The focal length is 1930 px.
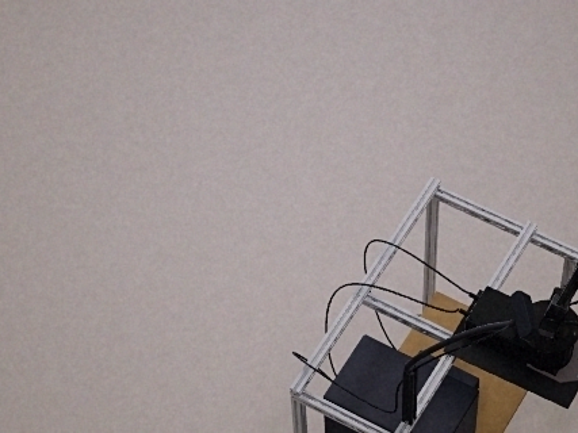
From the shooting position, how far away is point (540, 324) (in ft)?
11.156

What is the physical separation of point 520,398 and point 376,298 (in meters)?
0.482

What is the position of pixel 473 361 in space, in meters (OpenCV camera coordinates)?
(0.335, 0.265, 3.516)

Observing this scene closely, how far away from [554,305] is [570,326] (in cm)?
9.5

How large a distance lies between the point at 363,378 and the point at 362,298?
5.99 inches

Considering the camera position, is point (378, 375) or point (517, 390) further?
point (517, 390)

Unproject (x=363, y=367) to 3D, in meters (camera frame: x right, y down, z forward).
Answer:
(0.140, 0.285, 3.648)

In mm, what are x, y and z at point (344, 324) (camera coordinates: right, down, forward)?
(103, 200, 3584)

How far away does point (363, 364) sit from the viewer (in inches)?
143.73

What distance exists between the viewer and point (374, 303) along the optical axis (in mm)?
3630

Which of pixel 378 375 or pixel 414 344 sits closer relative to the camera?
pixel 378 375

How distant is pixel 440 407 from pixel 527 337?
50.0cm

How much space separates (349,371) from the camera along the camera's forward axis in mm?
3644

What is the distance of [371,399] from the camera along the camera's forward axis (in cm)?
360.8

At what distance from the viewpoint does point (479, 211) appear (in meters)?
3.738

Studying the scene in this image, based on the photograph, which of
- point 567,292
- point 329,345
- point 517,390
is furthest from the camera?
point 517,390

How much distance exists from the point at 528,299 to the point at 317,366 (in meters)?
0.521

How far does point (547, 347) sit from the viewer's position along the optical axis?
340.3 cm

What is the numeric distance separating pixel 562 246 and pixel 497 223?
0.135 m

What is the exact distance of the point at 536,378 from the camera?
3492mm

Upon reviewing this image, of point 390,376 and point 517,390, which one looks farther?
point 517,390

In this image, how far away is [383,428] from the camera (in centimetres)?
357.7

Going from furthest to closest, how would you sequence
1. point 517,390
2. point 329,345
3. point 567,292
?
point 517,390, point 329,345, point 567,292
